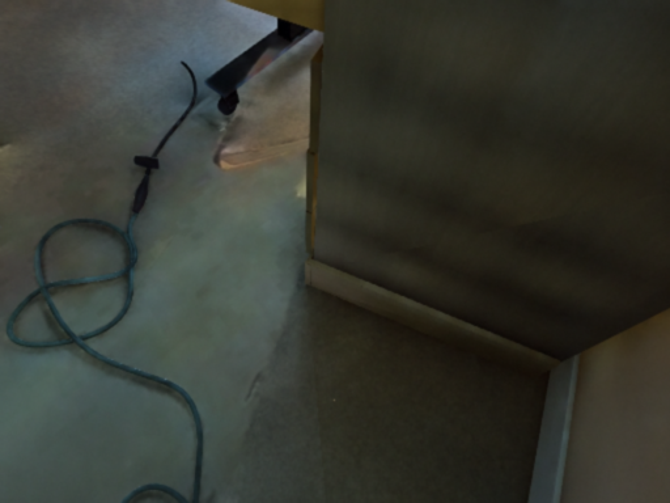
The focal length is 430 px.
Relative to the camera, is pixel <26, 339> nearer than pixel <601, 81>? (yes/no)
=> no
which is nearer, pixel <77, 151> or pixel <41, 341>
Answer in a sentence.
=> That's pixel <41, 341>.
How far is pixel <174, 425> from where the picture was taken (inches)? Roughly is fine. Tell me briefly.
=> Close to 33 inches.
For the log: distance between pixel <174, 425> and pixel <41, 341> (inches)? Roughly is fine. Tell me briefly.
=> About 13 inches apart.
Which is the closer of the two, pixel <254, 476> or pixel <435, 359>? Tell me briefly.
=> Pixel <254, 476>, by the look of it.
